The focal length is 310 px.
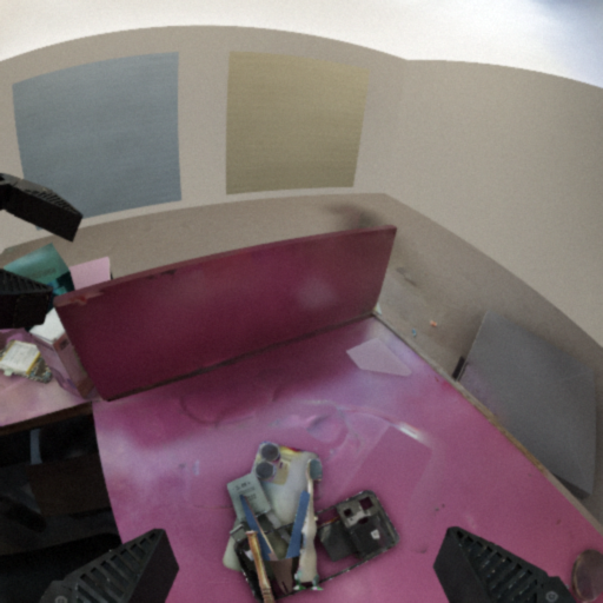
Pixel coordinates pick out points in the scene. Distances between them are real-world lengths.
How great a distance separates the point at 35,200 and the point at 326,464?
41.0 centimetres

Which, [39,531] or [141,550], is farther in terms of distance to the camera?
[39,531]

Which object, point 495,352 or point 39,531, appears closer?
point 39,531

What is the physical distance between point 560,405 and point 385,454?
1.722m

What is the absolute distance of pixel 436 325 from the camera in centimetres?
190.5

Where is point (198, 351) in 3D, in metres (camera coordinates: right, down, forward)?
(-0.145, 0.071, 0.419)

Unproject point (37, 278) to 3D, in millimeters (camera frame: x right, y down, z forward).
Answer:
(-506, -44, 444)

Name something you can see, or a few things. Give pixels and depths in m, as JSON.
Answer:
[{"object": "gold screwdriver", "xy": [267, 589], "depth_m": 0.203}]

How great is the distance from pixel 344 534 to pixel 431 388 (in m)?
0.266

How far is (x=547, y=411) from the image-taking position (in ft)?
4.149

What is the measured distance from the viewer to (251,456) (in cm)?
34.2

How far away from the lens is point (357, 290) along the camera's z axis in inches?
20.60

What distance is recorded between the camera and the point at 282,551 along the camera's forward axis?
25.0cm

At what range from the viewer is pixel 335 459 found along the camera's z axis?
0.347 meters

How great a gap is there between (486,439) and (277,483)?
0.304 m

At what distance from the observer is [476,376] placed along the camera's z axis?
4.831ft

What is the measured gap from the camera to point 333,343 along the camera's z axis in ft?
1.682

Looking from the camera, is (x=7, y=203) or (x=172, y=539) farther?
(x=172, y=539)
